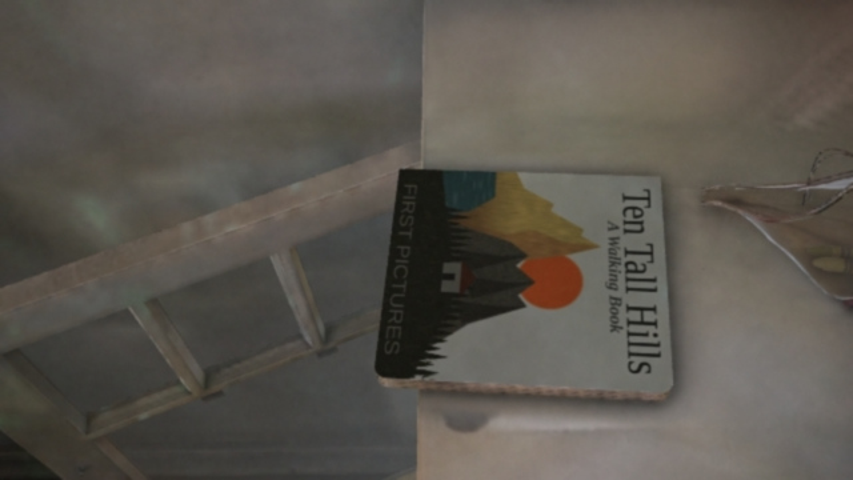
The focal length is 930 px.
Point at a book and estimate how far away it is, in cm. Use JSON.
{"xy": [521, 307], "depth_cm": 58.9}
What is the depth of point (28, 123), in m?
0.922
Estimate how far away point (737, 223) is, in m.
0.631
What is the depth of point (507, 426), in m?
0.563
